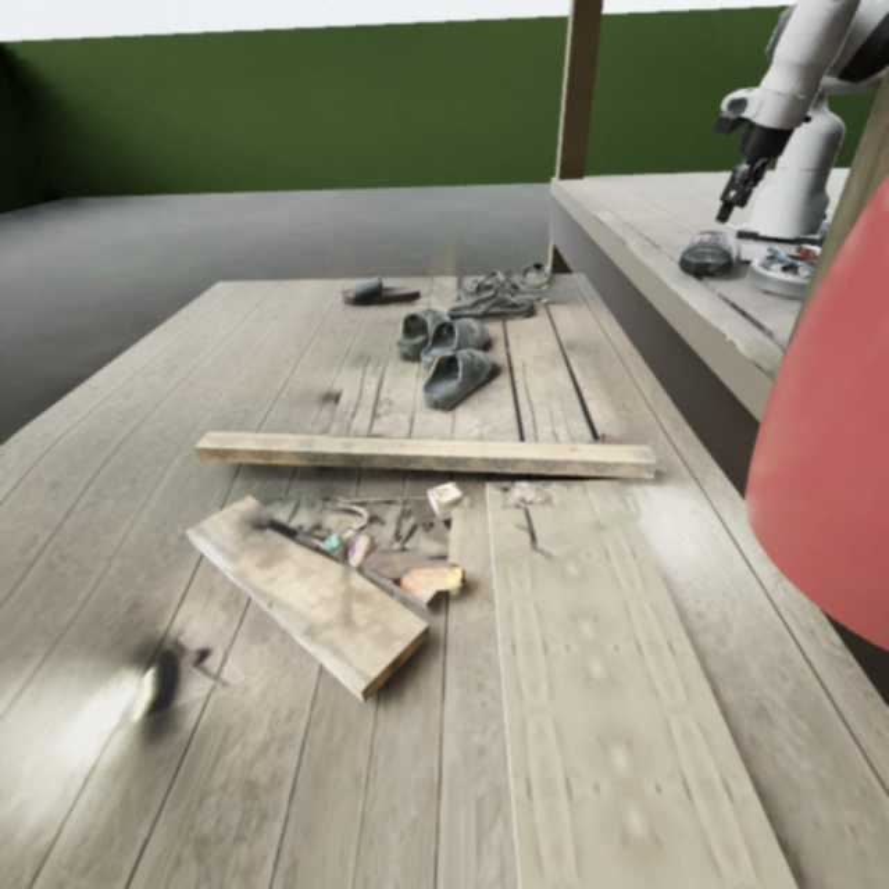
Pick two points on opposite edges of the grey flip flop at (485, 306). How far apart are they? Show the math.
Physical size ≈ 24.8 cm
Opposite edges: (447, 310), (534, 303)
Size in the image = √((534 − 447)² + (310 − 303)²) = 87 px
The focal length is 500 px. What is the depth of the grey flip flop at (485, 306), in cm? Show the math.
Distance from the camera = focal length × physical size ÷ size in the image = 500 × 24.8 ÷ 87 = 142.5 cm
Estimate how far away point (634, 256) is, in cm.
116.4
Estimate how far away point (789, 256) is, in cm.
97.7
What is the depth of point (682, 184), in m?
2.008
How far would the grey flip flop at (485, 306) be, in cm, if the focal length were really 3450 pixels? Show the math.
Distance from the camera = focal length × physical size ÷ size in the image = 3450 × 24.8 ÷ 87 = 983.4 cm
